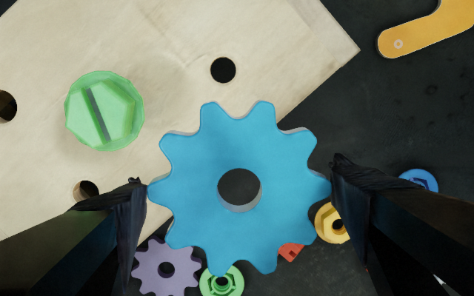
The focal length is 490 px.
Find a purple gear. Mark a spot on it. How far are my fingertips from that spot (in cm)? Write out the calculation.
Where the fingertips would meet: pixel (238, 176), depth ≈ 15.3 cm
Purple gear: pixel (172, 281), depth ≈ 37.7 cm
Ahead = object depth - fingertip depth = 37.7 - 15.3 = 22.4 cm
Right of the fingertips ≈ -5.0 cm
Down from the fingertips ≈ 9.4 cm
Total distance = sqrt(ahead^2 + right^2 + down^2) = sqrt(22.4^2 + (-5.0)^2 + 9.4^2) = 24.8 cm
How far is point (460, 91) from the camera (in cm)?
37.0
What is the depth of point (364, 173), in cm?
13.5
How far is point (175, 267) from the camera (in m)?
0.376
